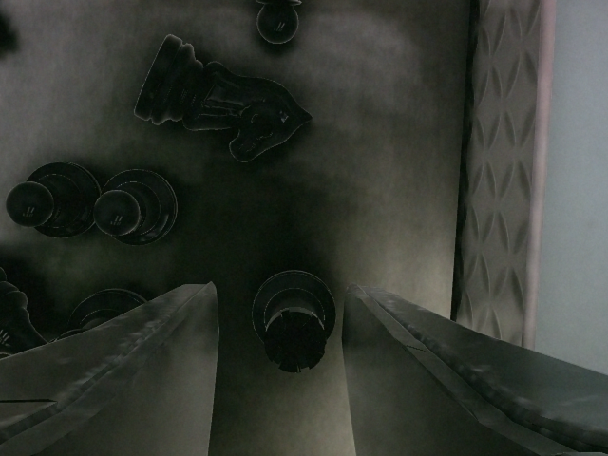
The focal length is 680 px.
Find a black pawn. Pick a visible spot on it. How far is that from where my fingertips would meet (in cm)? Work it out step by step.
Where the fingertips would meet: at (280, 279), depth ≈ 10.0 cm
Black pawn: at (127, 199), depth ≈ 12.1 cm
Forward = object depth - fingertip depth = 12.1 - 10.0 = 2.1 cm
Right of the fingertips ≈ -2.7 cm
Down from the fingertips ≈ -1.3 cm
Total distance = sqrt(forward^2 + right^2 + down^2) = sqrt(2.1^2 + (-2.7)^2 + (-1.3)^2) = 3.7 cm
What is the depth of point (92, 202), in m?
0.139
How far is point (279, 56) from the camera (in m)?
0.141
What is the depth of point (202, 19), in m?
0.141
